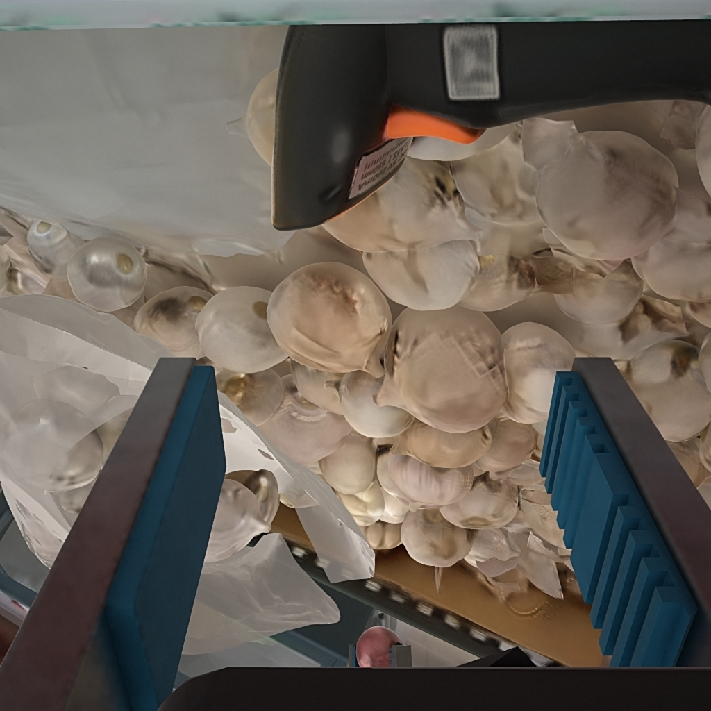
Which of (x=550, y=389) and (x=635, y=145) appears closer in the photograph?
(x=635, y=145)

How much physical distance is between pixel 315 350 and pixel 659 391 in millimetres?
169

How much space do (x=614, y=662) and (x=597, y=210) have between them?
20.8cm

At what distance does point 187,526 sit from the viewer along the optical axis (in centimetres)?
9.2

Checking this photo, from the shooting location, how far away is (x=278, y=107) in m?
0.214

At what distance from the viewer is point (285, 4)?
0.126m

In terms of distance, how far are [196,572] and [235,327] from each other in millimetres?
284

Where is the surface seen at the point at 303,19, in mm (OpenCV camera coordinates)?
(-10, -62, 128)

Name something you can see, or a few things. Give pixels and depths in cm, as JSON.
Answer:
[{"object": "heaped garlic bulb", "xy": [105, 287], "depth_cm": 40.8}]

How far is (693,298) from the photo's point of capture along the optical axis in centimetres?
29.4

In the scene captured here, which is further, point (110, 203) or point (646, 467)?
point (110, 203)

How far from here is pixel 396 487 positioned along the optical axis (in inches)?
18.77

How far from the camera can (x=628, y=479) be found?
8.7 cm

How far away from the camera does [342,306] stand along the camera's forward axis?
33.2 centimetres

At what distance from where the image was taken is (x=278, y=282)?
1.331ft

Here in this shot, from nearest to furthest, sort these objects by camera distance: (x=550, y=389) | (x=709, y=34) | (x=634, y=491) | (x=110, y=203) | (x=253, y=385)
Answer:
(x=634, y=491), (x=709, y=34), (x=550, y=389), (x=110, y=203), (x=253, y=385)

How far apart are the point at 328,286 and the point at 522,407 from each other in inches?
4.35

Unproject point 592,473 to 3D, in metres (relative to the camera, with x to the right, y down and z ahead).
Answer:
(0.032, 0.016, 0.092)
